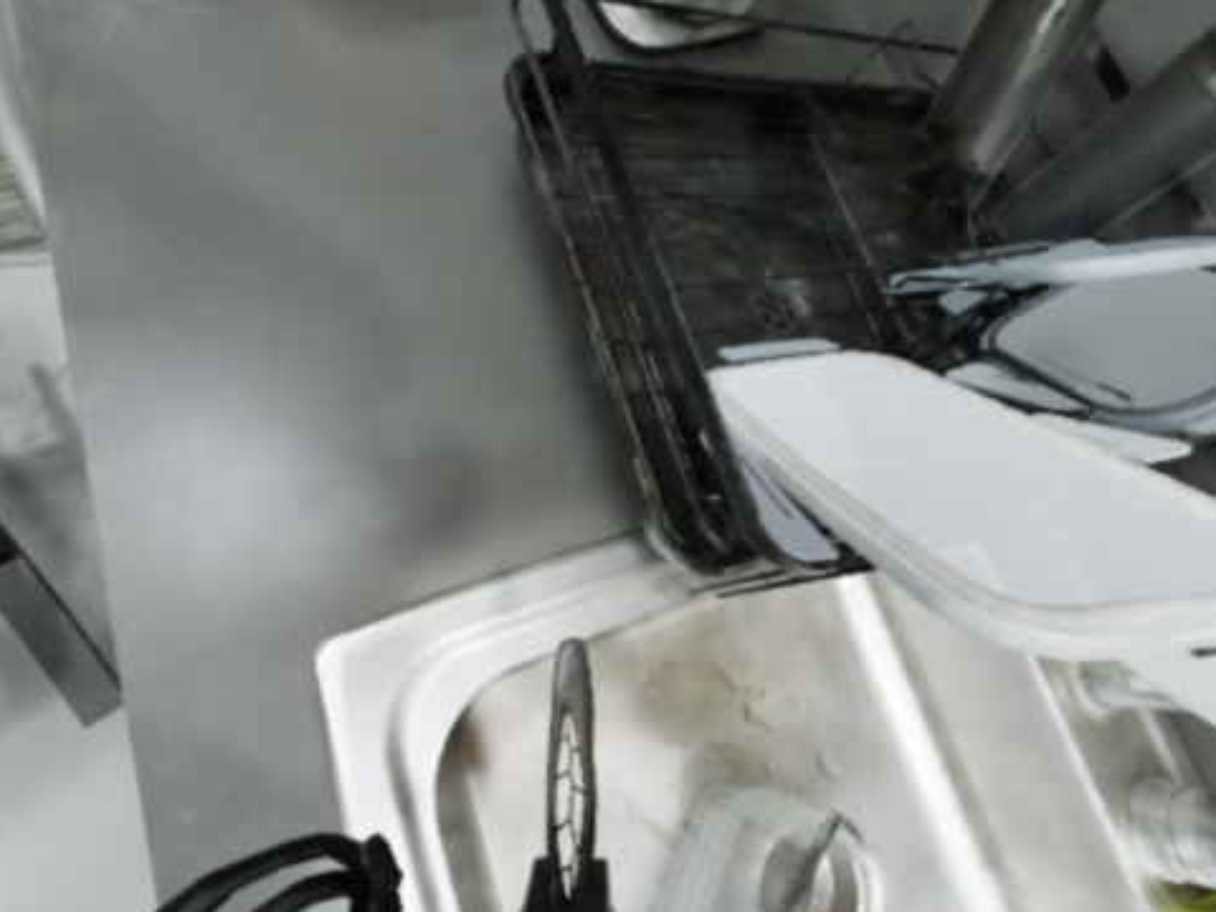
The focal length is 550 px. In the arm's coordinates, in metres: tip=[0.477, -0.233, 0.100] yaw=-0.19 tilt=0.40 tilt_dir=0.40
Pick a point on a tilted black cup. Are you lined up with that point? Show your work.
Tilted black cup: at (991, 77)
Going straight down, the gripper lands at: (483, 766)
Gap right in the image ≈ 0.233 m
Gap up in the image ≈ 0.380 m
Image right, in the arm's axes = (cos(yaw), sin(yaw)) = (cos(-0.19), sin(-0.19)) = (0.982, -0.189)
Image up, in the arm's axes = (-sin(yaw), cos(yaw)) = (0.189, 0.982)
Move = gap right × image right + gap up × image up = 0.233 × (0.982, -0.189) + 0.380 × (0.189, 0.982) = (0.301, 0.329) m
Goal = tip + move = (0.477, -0.233) + (0.301, 0.329) = (0.778, 0.096) m
Distance to move = √(0.301² + 0.329²) = 0.446 m
Lined up (within 0.02 m)? 0.446 ≥ 0.02, so no
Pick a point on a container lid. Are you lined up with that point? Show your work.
Container lid: at (1121, 262)
Going straight down, the gripper lands at: (483, 766)
Gap right in the image ≈ 0.187 m
Gap up in the image ≈ 0.207 m
Image right, in the arm's axes = (cos(yaw), sin(yaw)) = (cos(-0.19), sin(-0.19)) = (0.982, -0.189)
Image up, in the arm's axes = (-sin(yaw), cos(yaw)) = (0.189, 0.982)
Move = gap right × image right + gap up × image up = 0.187 × (0.982, -0.189) + 0.207 × (0.189, 0.982) = (0.223, 0.168) m
Goal = tip + move = (0.477, -0.233) + (0.223, 0.168) = (0.700, -0.065) m
Distance to move = √(0.223² + 0.168²) = 0.279 m
Lined up (within 0.02 m)? 0.279 ≥ 0.02, so no
